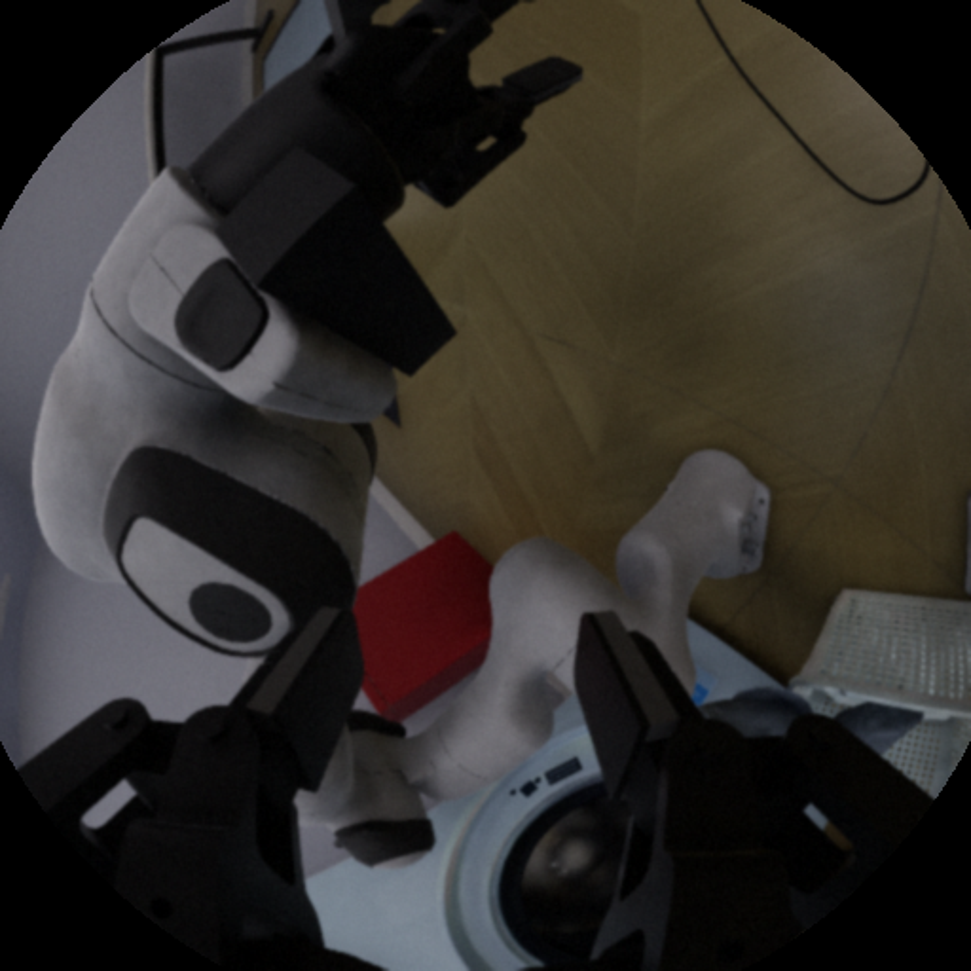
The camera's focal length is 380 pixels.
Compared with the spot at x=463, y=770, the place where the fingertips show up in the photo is higher.
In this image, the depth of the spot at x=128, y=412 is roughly 83 millimetres.
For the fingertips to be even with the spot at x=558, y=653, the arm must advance 214 millimetres.
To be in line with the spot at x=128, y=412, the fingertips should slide 113 millimetres left.
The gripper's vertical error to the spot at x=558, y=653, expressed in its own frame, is 166 millimetres down.
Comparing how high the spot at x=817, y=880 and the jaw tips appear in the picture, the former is lower.
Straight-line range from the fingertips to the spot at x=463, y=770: 367 millimetres.
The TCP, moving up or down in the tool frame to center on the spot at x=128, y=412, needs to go 60 millimetres up.
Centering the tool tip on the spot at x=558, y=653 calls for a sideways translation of 72 millimetres right.
